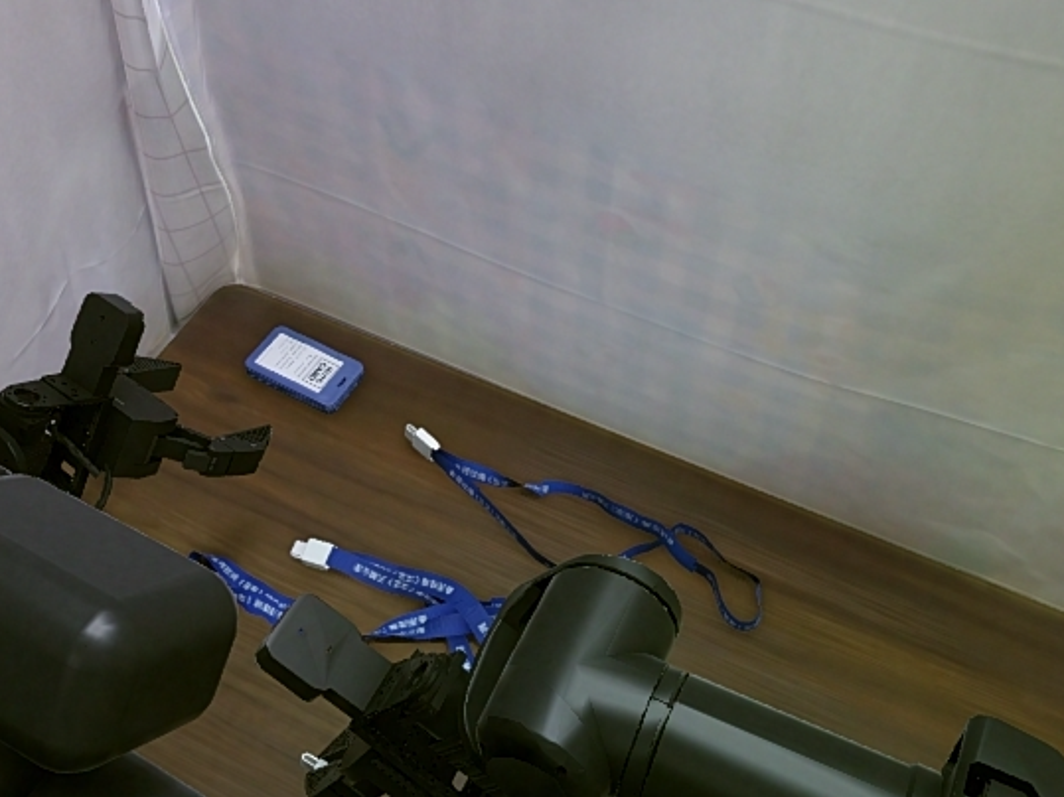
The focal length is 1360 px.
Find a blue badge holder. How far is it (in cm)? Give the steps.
Pixel: (308, 358)
Edges: (260, 343), (349, 388)
Size in the image = √((349 − 260)² + (388 − 343)²) = 100 px
Actual size ≈ 11.1 cm
Distance = focal length × actual size / size in the image = 1360 × 11.1 / 100 = 151.0 cm
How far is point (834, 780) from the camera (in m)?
0.66
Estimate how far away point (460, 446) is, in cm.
138.3
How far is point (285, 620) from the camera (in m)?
0.82
